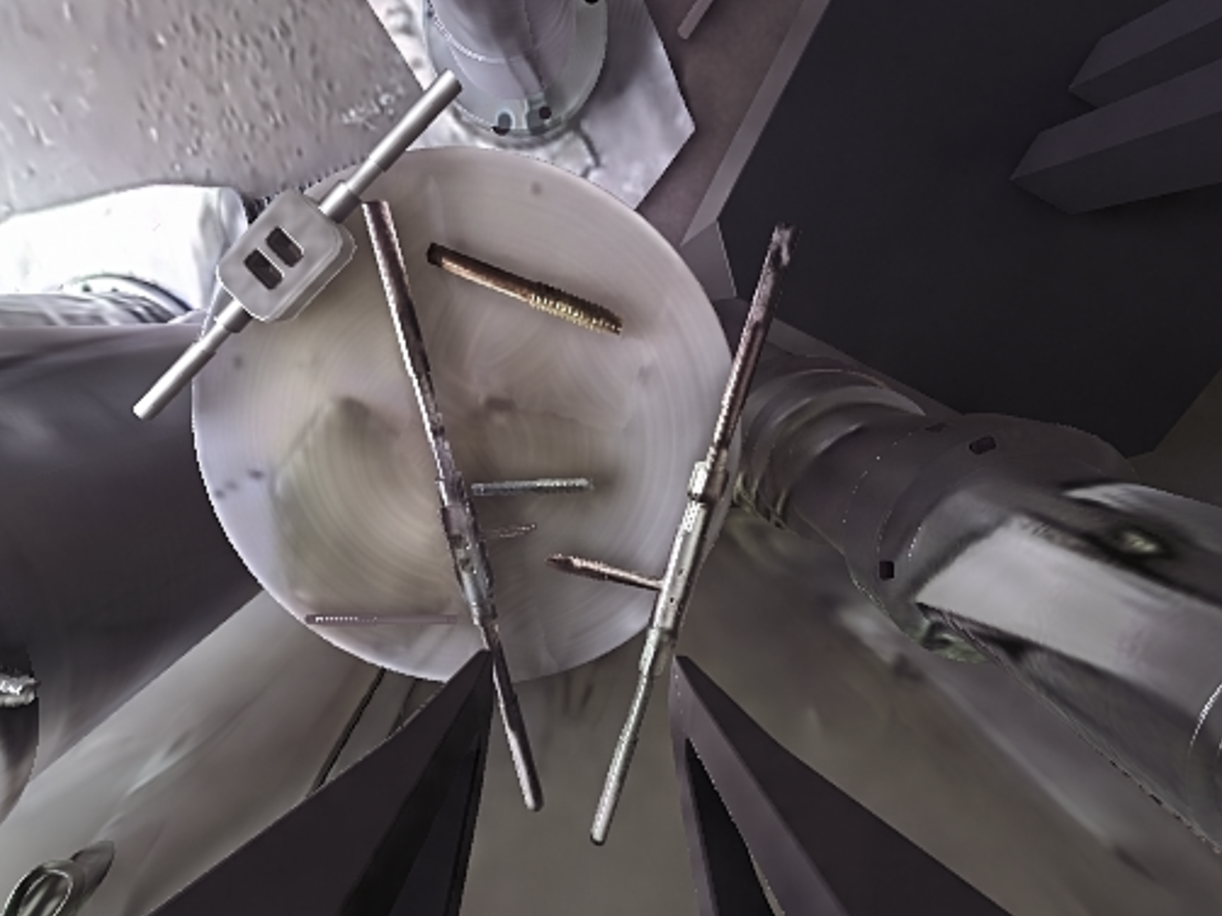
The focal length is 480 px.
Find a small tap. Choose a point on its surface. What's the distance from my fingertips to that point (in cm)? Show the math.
Where the fingertips would meet: at (581, 677), depth: about 10.2 cm
Small tap: at (499, 278), depth: about 17.6 cm
Ahead = object depth - fingertip depth = 17.6 - 10.2 = 7.4 cm
Right of the fingertips: about -2.8 cm
Down from the fingertips: about -10.9 cm
Distance = sqrt(ahead^2 + right^2 + down^2) = sqrt(7.4^2 + (-2.8)^2 + (-10.9)^2) = 13.5 cm
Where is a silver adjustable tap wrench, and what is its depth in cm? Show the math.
Location: (287, 212)
Edges: (136, 413), (456, 78)
Size in pixels = sqrt((456 - 136)^2 + (413 - 78)^2) = 463 px
True size: about 17.5 cm
Distance = focal length * true size / size in pixels = 480 * 17.5 / 463 = 18.1 cm
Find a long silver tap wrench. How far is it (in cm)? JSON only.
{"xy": [713, 494], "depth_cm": 18.6}
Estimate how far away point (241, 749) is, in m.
0.397
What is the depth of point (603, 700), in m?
0.429
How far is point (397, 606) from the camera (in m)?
0.219
